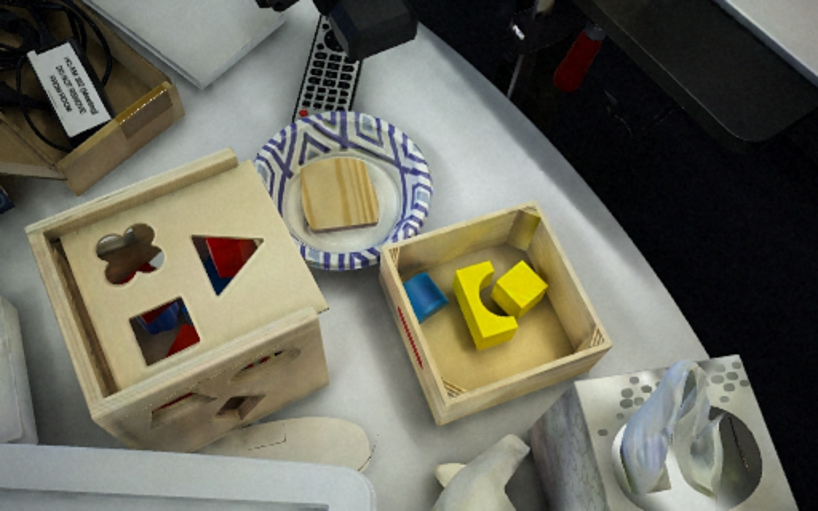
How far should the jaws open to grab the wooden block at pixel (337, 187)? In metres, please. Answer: 0.063 m.
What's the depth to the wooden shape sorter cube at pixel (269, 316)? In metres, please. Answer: 0.463 m.
